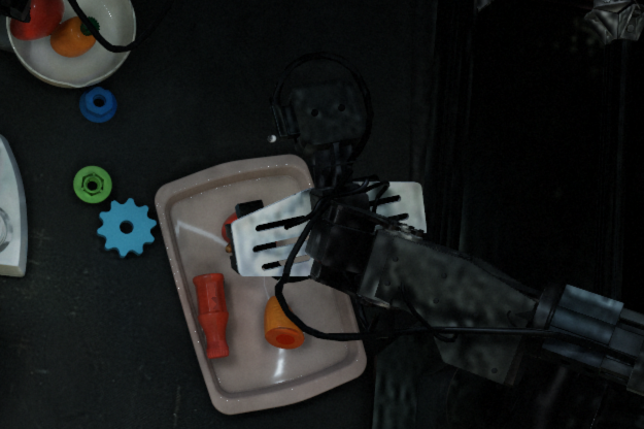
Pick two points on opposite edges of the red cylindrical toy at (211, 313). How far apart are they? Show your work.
Physical size ≈ 7.4 cm
Opposite edges: (207, 274), (217, 357)
Size in the image = sqrt((217 - 207)^2 + (357 - 274)^2) = 84 px
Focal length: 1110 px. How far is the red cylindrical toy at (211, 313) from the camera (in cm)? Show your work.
Distance = focal length * physical size / size in the image = 1110 * 7.4 / 84 = 97.8 cm
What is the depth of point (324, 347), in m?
1.02
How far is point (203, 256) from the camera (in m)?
1.01
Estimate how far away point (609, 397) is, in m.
0.83
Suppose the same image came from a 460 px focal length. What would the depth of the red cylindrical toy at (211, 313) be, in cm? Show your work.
Distance = focal length * physical size / size in the image = 460 * 7.4 / 84 = 40.5 cm
